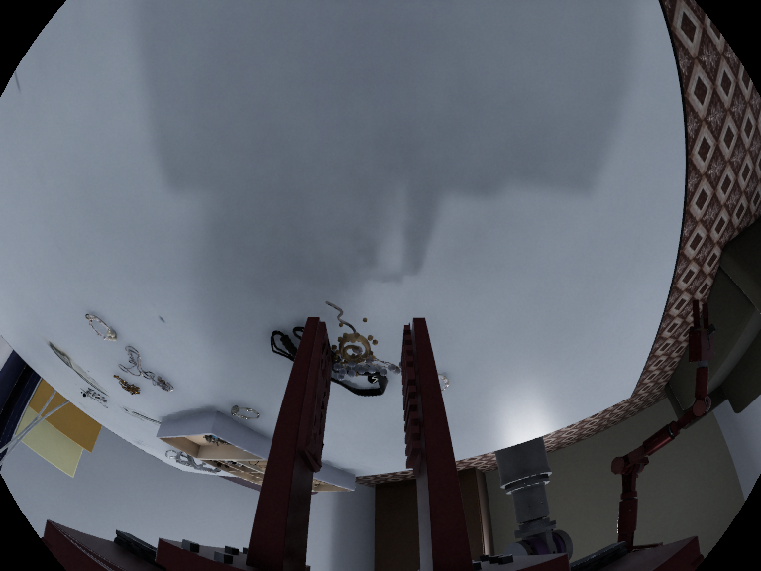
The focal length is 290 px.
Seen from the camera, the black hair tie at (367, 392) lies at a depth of 17.4 centimetres.
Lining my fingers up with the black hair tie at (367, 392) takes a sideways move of 0.4 centimetres left.
